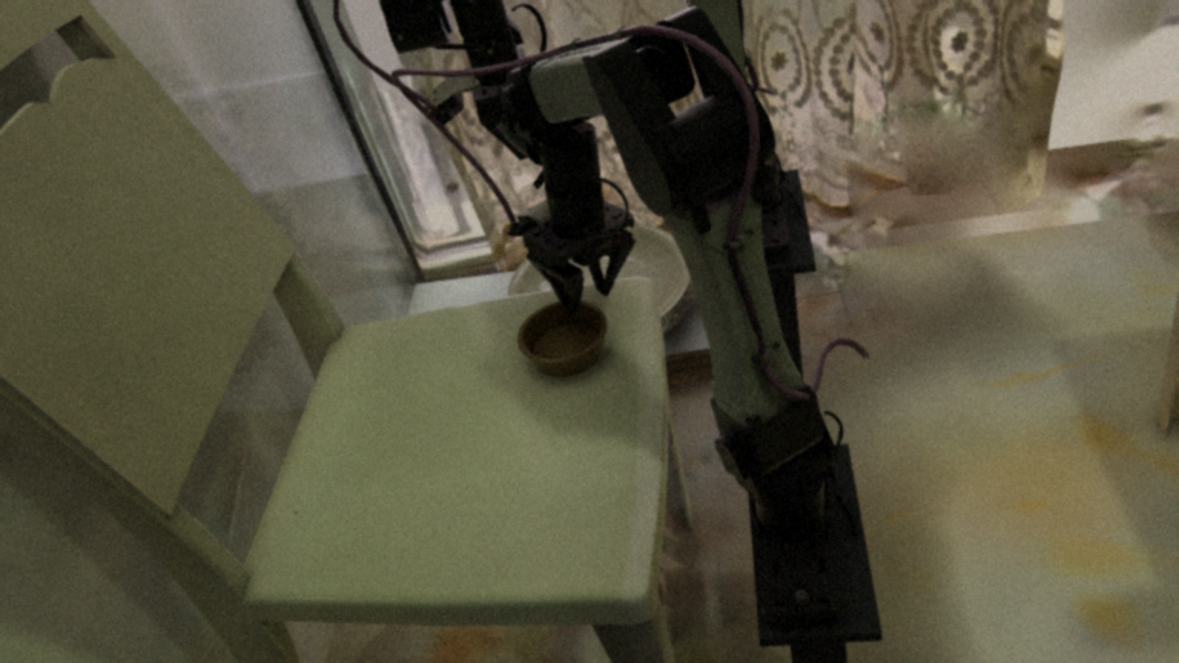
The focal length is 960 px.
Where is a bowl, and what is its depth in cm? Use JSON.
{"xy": [582, 341], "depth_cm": 105.6}
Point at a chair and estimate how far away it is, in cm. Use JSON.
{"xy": [462, 421], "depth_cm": 100.9}
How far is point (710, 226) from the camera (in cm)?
68.5
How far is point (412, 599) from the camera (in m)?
0.86
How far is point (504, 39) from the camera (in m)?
1.05
